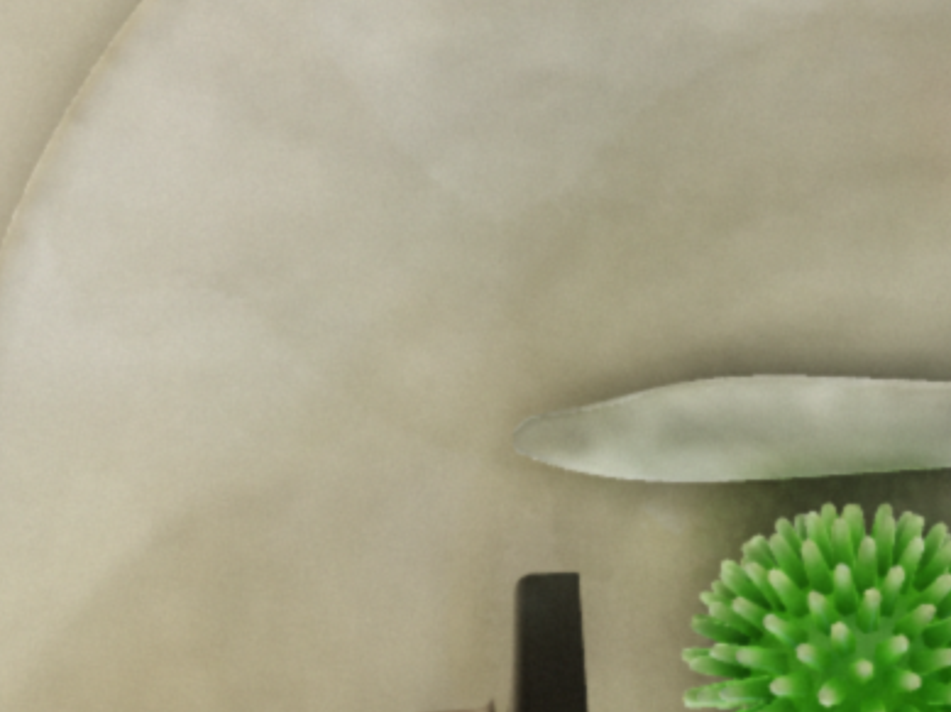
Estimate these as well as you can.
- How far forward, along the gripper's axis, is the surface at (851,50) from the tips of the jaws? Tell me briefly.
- Around 1.2 centimeters forward.
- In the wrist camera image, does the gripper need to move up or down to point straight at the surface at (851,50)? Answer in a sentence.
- Move up in the image.
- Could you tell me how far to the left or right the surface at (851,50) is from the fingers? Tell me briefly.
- About 0.4 centimeters to the right.
